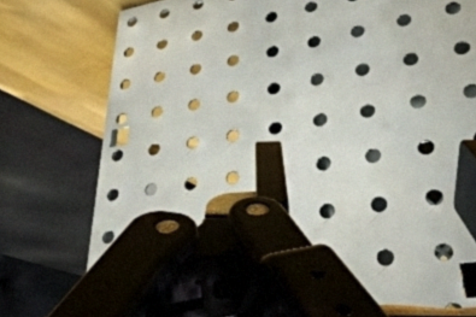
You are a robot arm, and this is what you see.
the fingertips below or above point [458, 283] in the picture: above
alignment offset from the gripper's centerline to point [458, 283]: 56 mm to the right and 82 mm down
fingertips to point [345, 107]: 145 mm
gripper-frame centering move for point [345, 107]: 16 mm to the right and 32 mm down
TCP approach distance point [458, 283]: 61 mm
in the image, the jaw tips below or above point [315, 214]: above
